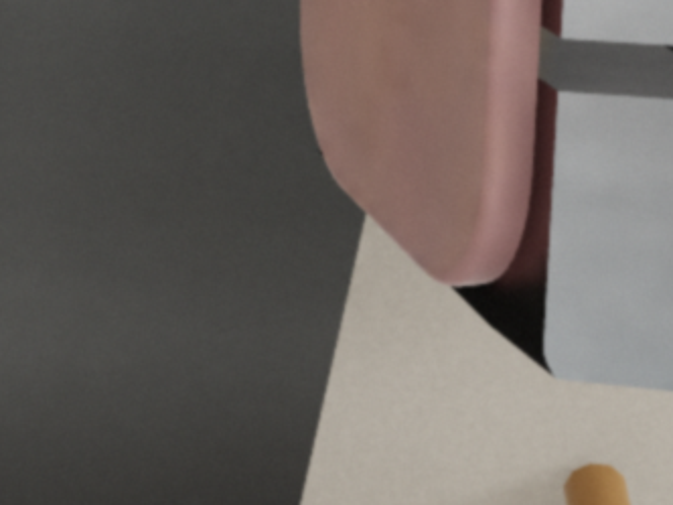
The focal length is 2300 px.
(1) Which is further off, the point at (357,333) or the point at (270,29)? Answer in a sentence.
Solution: The point at (357,333) is more distant.
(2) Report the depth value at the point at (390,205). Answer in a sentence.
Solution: The camera is 0.130 m from the point at (390,205).
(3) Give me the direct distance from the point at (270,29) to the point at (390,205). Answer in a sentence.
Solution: They're about 0.542 m apart.
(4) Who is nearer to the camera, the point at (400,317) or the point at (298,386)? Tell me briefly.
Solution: Going with the point at (298,386).
